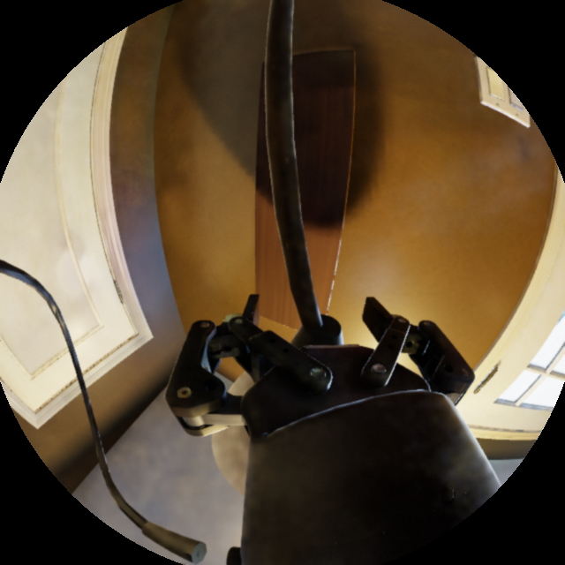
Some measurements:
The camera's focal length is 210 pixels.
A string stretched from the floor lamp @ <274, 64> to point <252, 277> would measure 505 millimetres.
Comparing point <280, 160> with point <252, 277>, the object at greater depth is point <252, 277>.
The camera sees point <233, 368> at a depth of 869 millimetres.
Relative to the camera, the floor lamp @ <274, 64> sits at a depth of 71 millimetres.
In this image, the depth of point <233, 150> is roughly 413 millimetres.
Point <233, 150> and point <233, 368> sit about 849 millimetres from each other.
